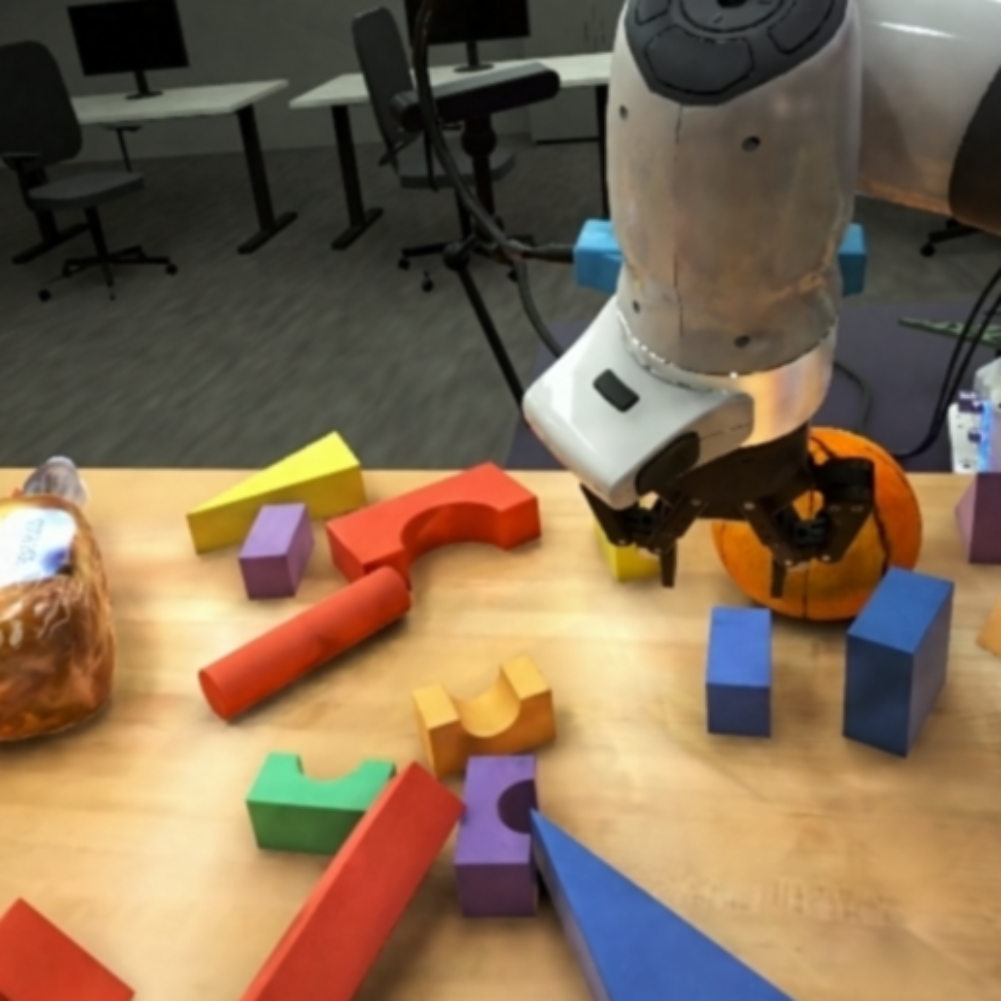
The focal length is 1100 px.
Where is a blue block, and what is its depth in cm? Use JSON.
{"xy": [733, 648], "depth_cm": 66.2}
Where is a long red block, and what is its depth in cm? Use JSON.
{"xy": [333, 924], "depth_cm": 50.3}
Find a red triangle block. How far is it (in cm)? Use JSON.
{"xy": [70, 1000], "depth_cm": 51.8}
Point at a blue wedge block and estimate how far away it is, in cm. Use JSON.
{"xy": [642, 955], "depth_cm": 48.3}
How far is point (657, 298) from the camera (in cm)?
40.3
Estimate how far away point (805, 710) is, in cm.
66.3
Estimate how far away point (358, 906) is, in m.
0.513
